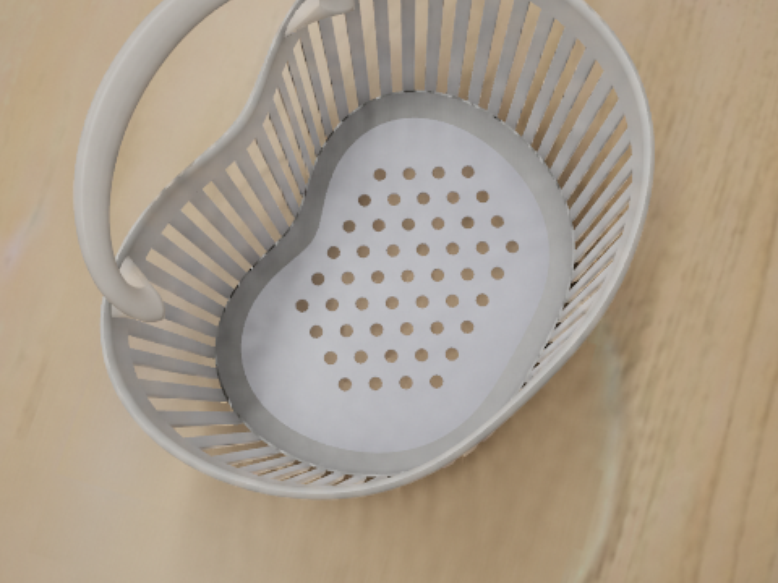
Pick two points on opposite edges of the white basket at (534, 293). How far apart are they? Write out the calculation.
True size ≈ 13.0 cm
Edge pixels: (81, 250), (652, 185)
Size in pixels = √((652 − 81)² + (250 − 185)²) = 575 px
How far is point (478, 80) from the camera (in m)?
0.343
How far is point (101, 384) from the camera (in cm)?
35.2
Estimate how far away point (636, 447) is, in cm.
34.5
